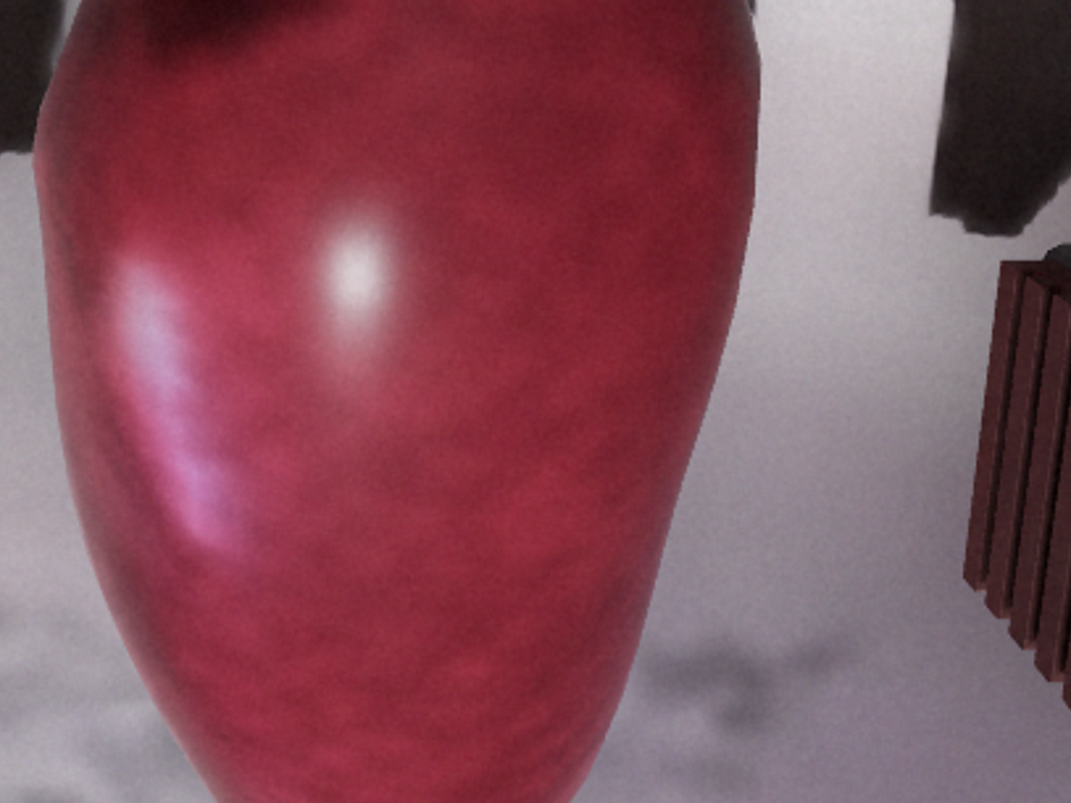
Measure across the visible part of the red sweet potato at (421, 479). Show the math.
Actual size ≈ 3.8 cm
Opposite edges: (69, 479), (684, 479)
Size in the image = 684 - 69 = 615 px
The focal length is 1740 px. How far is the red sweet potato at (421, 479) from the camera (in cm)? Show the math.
Distance = focal length * actual size / size in the image = 1740 * 3.8 / 615 = 10.8 cm
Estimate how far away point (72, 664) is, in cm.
16.1
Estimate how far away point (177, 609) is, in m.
0.108
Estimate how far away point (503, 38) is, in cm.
8.7
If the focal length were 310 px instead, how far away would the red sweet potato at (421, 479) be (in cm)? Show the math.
Distance = focal length * actual size / size in the image = 310 * 3.8 / 615 = 1.9 cm
